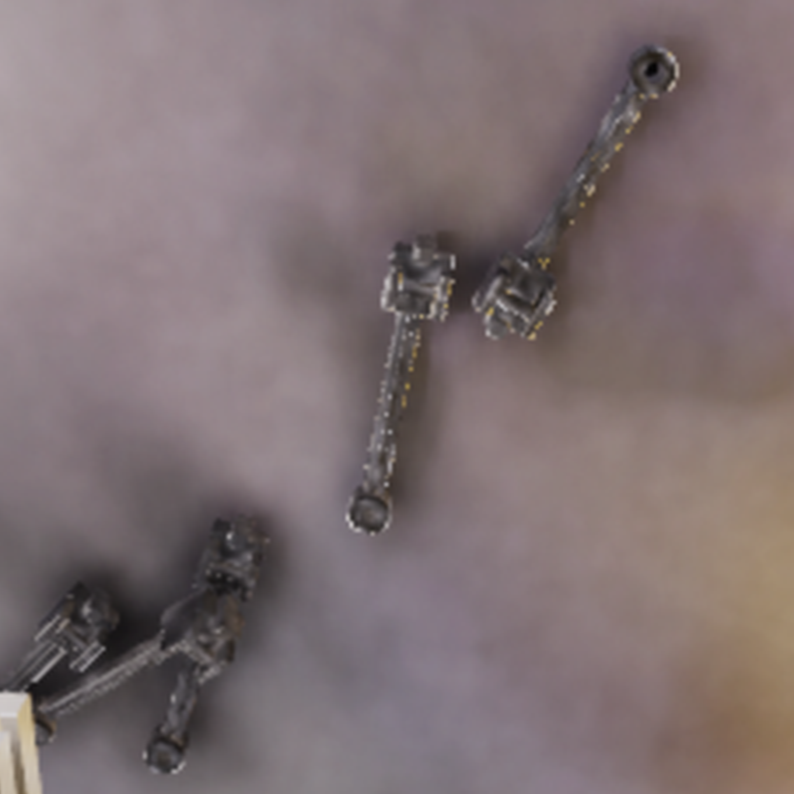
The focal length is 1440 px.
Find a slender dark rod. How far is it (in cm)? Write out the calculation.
Pixel: (428, 271)
Endpoints: (368, 534), (428, 234)
Size in the image = sqrt((428 - 368)^2 + (534 - 234)^2) = 306 px
Physical size ≈ 5.1 cm
Depth = focal length * physical size / size in the image = 1440 * 5.1 / 306 = 24.0 cm
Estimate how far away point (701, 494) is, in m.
0.243
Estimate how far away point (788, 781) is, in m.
0.264
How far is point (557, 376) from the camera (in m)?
0.235
